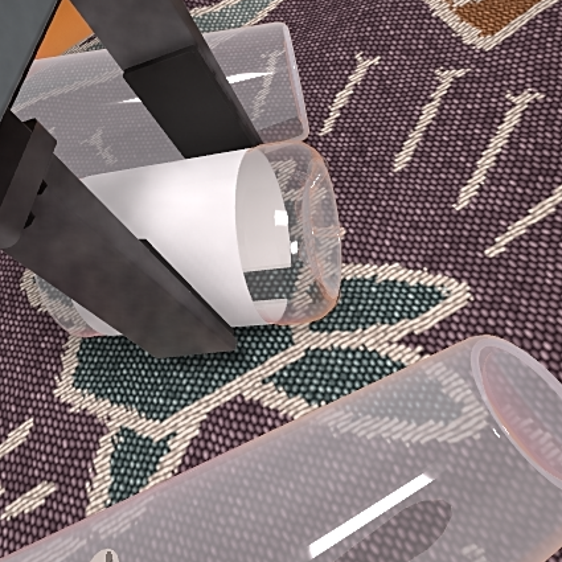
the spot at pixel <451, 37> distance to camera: 286 mm
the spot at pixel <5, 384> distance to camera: 245 mm
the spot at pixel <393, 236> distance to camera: 233 mm
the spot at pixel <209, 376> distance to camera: 220 mm
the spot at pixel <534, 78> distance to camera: 256 mm
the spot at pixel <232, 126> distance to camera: 221 mm
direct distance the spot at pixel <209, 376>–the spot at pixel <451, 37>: 188 mm
